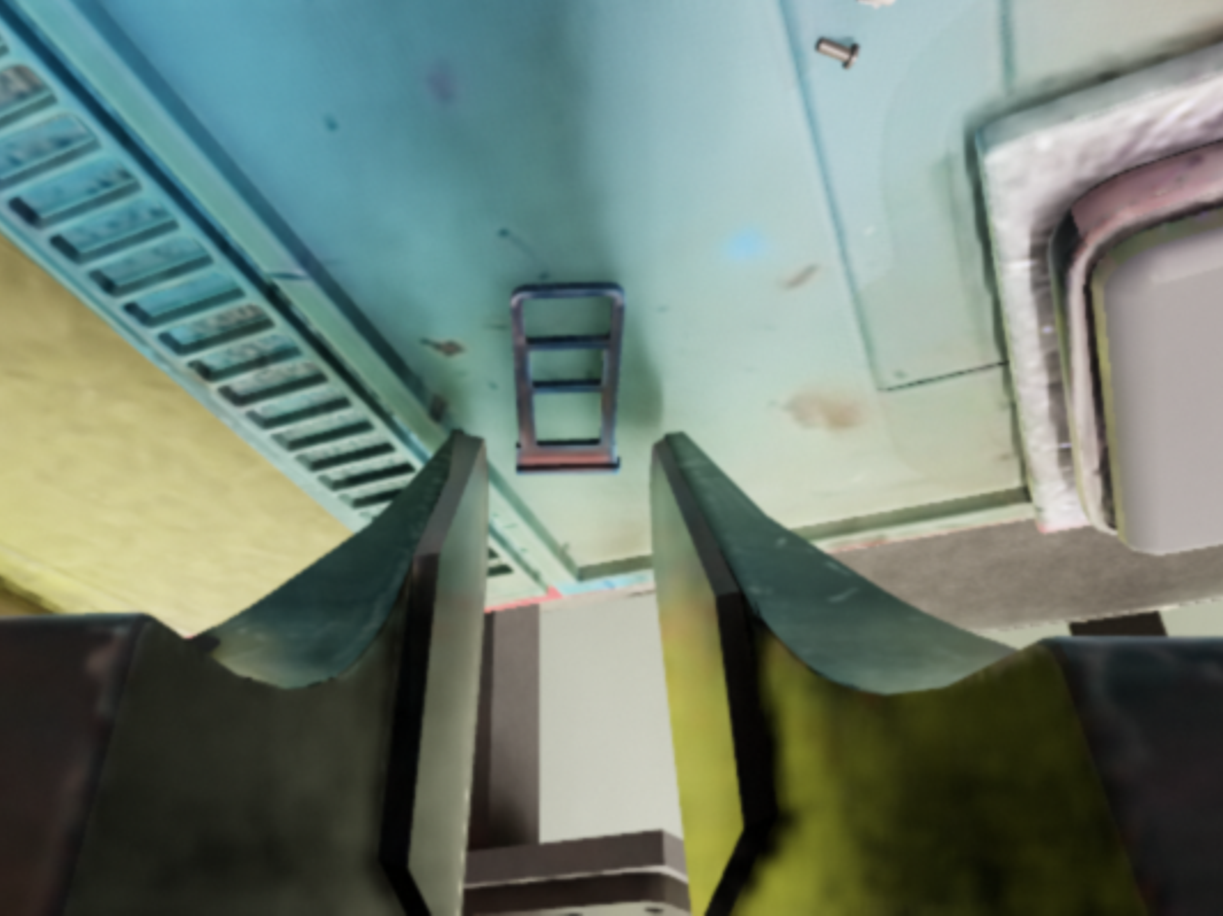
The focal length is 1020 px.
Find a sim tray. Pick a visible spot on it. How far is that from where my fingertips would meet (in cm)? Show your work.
Where the fingertips would meet: pixel (563, 427), depth ≈ 14.4 cm
Sim tray: pixel (572, 455), depth ≈ 15.9 cm
Forward = object depth - fingertip depth = 15.9 - 14.4 = 1.5 cm
Right of the fingertips ≈ 0.2 cm
Down from the fingertips ≈ 0.4 cm
Straight-line distance = √(forward² + right² + down²) = √(1.5² + 0.2² + 0.4²) = 1.6 cm
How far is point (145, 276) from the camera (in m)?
0.129
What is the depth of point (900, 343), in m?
0.138
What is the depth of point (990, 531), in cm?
57.9
